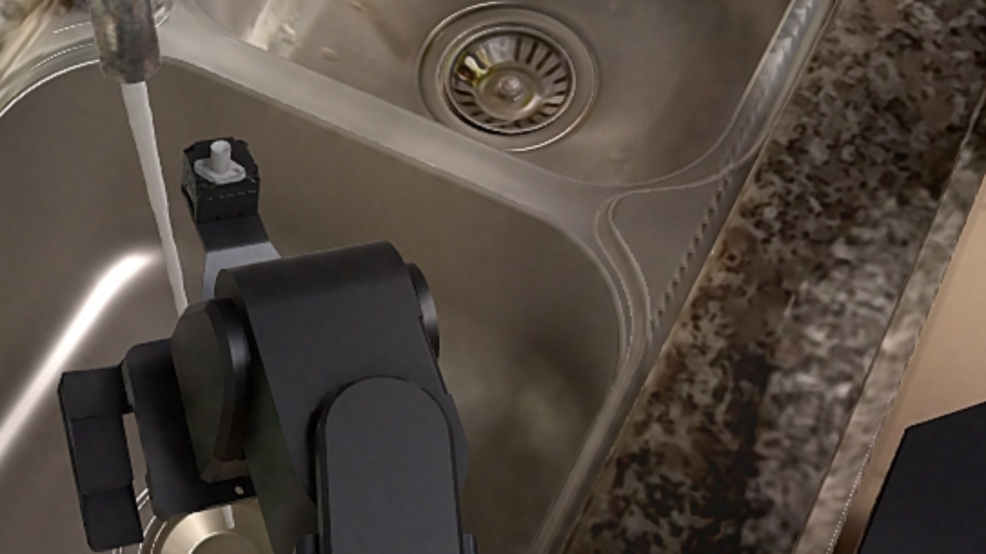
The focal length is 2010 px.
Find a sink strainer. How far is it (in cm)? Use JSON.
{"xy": [514, 71], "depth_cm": 128.4}
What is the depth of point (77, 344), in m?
1.16
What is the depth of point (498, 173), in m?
1.03
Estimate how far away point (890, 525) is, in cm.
145.3
